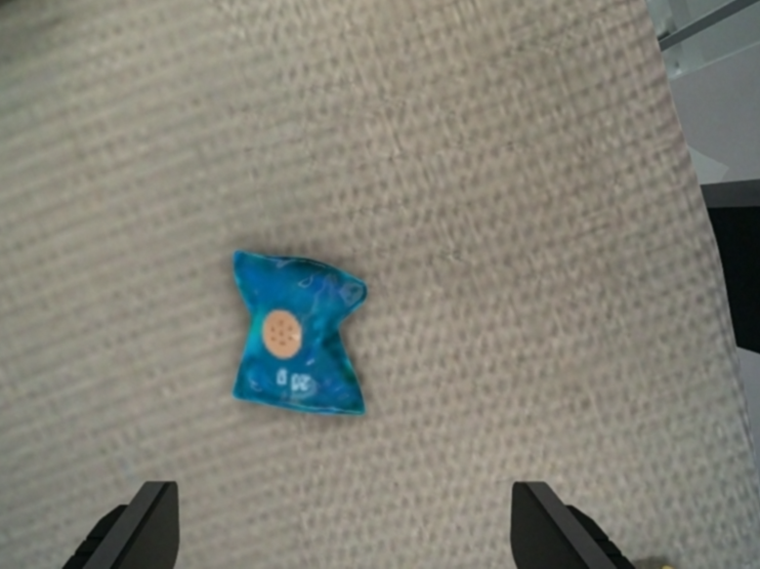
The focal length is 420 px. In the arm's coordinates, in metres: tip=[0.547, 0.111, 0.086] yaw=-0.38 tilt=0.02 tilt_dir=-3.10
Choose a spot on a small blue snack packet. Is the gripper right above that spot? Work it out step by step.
Small blue snack packet: at (286, 360)
Where the gripper would land: (341, 365)
Error right in the picture ≈ -0.028 m
Error up in the picture ≈ 0.004 m
Picture right, in the arm's axes = (cos(yaw), sin(yaw)) = (cos(-0.38), sin(-0.38)) = (0.929, -0.371)
Picture up, in the arm's axes = (-sin(yaw), cos(yaw)) = (0.371, 0.929)
Move = error right · picture right + error up · picture up = -0.028 · (0.929, -0.371) + 0.004 · (0.371, 0.929) = (-0.025, 0.014) m
Goal = tip + move = (0.547, 0.111) + (-0.025, 0.014) = (0.522, 0.125) m
Length of the move = √((-0.025)² + 0.014²) = 0.029 m
Lined up (within 0.02 m)? 0.029 ≥ 0.02, so no
